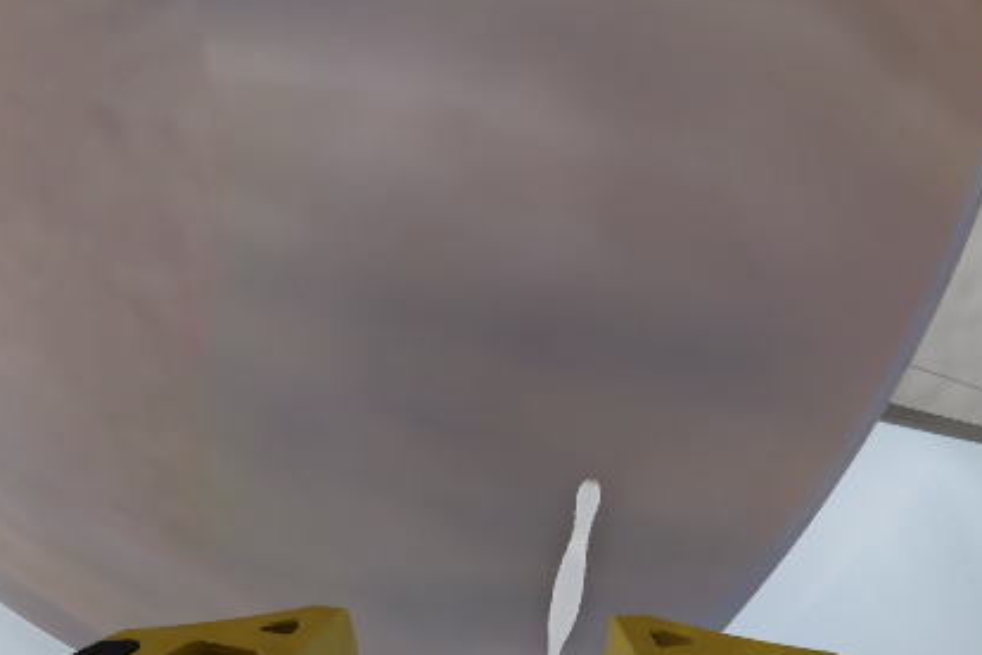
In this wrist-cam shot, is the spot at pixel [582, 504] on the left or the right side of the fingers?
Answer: right
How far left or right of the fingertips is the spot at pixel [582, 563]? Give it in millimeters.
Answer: 25 to the right
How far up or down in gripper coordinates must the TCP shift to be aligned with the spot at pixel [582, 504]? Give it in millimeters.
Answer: 15 down
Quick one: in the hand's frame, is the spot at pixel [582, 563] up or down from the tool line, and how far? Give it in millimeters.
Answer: 37 down
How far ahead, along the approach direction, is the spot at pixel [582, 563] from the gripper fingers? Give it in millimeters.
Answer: 66
